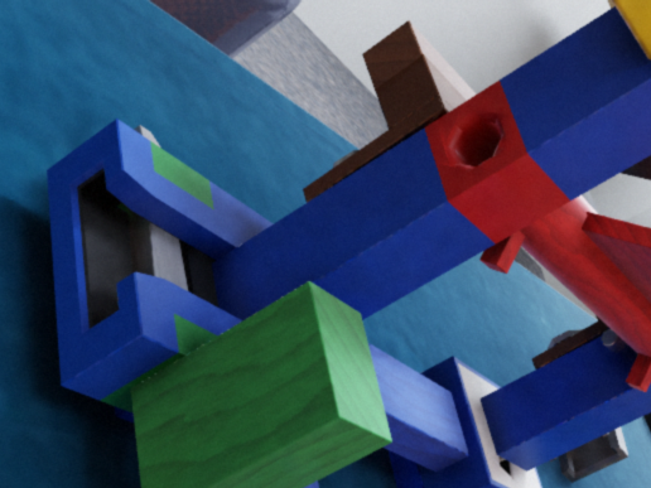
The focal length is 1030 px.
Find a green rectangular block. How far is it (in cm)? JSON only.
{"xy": [299, 395], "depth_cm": 17.2}
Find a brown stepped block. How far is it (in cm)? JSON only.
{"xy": [437, 88], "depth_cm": 21.0}
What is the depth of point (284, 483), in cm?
18.2
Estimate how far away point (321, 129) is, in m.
0.394
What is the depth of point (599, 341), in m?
0.300
